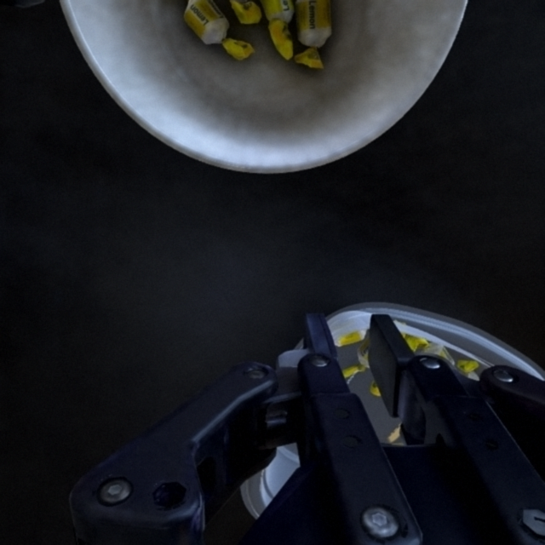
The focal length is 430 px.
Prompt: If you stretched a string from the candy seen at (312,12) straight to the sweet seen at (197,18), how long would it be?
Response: Somewhere around 2.3 in.

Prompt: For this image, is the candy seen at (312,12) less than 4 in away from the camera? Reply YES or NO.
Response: NO

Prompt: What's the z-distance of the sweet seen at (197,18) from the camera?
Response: Looks like 8.4 in.

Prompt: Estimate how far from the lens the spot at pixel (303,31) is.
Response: Close to 8.7 in.

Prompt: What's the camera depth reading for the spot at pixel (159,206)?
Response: Looks like 10.4 in.

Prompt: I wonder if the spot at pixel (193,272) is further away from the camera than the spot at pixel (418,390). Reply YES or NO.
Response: YES

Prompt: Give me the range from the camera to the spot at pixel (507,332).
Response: Estimated at 11.7 in.

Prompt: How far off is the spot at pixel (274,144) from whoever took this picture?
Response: Somewhere near 8.3 in.

